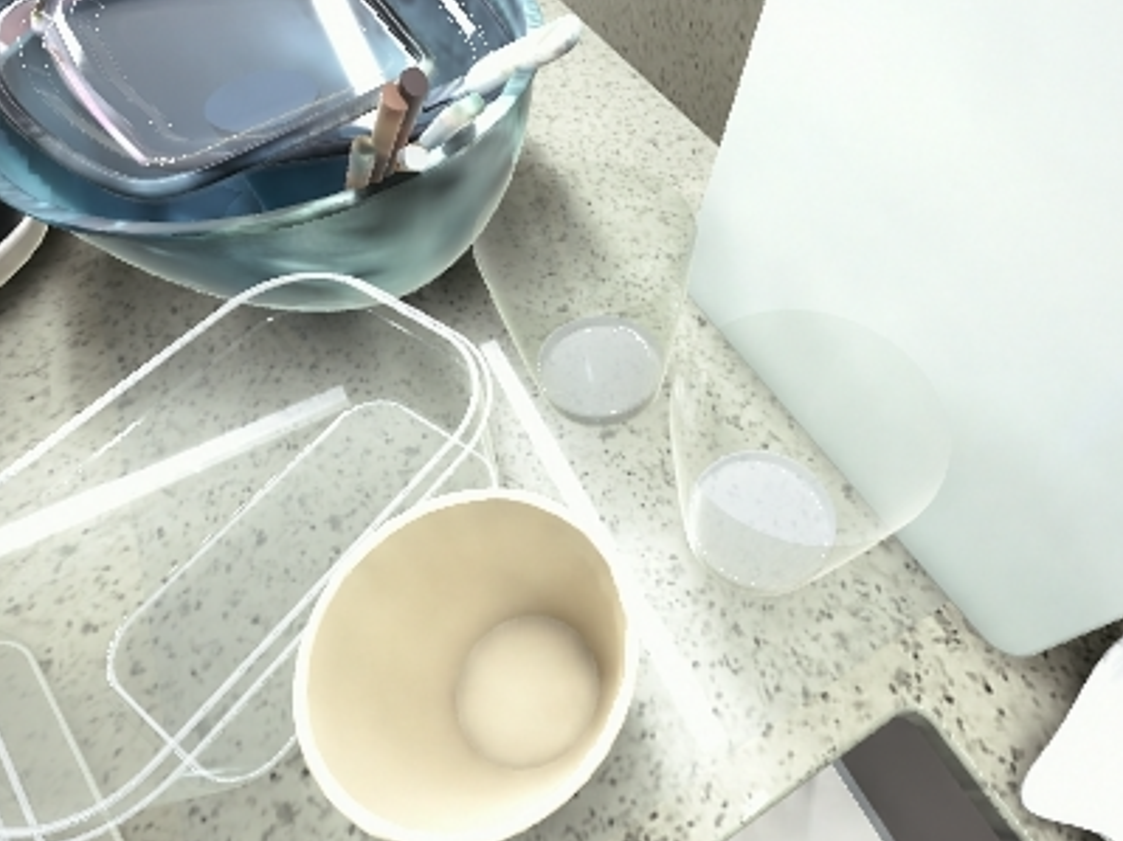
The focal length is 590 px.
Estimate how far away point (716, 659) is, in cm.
24.4
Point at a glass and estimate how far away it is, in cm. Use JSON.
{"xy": [831, 431], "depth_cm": 25.3}
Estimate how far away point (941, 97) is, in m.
0.192
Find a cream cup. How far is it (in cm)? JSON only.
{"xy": [479, 645], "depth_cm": 24.3}
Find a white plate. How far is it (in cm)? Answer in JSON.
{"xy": [15, 257], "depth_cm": 33.2}
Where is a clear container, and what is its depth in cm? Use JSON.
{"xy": [153, 668], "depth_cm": 24.3}
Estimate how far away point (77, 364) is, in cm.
32.5
